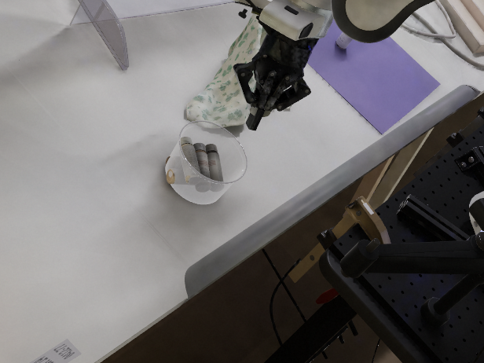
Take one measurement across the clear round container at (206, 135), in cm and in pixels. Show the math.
True size ≈ 12.6 cm
Edges: (174, 190), (231, 133)
Size in the image = √((231 − 174)² + (190 − 133)²) = 81 px
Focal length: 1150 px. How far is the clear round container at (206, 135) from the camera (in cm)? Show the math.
Distance from the camera = focal length × true size ÷ size in the image = 1150 × 12.6 ÷ 81 = 178.9 cm
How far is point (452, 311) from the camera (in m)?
1.842
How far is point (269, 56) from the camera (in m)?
1.686
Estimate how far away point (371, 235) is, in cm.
184.6
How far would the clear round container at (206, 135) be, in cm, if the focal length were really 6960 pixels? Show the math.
Distance from the camera = focal length × true size ÷ size in the image = 6960 × 12.6 ÷ 81 = 1082.7 cm
